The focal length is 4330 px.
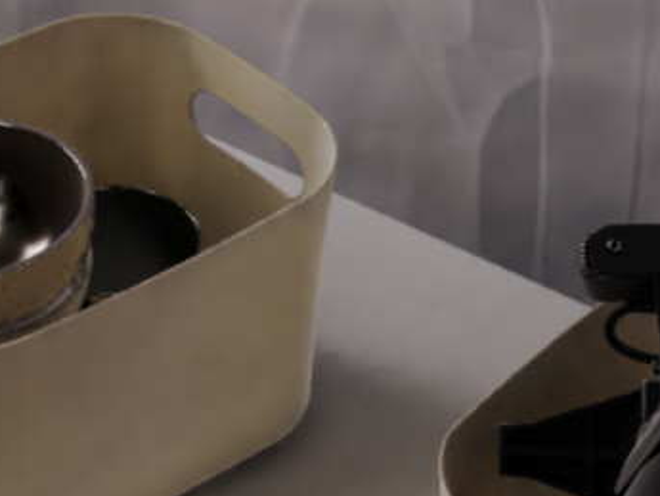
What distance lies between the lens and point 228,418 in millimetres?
1887

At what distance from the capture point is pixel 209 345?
72.72 inches

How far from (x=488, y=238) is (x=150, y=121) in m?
0.24

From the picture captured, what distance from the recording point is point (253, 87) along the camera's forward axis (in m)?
1.92

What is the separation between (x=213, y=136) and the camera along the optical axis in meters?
2.23

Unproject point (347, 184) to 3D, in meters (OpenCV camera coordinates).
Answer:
(0.009, -0.032, 2.183)

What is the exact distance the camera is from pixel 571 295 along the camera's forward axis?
213.2 centimetres

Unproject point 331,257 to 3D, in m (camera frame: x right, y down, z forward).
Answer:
(0.001, 0.005, 2.050)

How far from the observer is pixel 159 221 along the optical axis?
6.402 feet

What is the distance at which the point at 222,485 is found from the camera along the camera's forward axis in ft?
6.28

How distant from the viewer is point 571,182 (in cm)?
209.4

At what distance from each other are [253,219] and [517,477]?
23.6cm

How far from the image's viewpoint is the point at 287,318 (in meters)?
1.88

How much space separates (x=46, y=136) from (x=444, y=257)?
274 millimetres

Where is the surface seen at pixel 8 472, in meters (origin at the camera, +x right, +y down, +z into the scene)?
(-0.134, 0.093, 1.801)
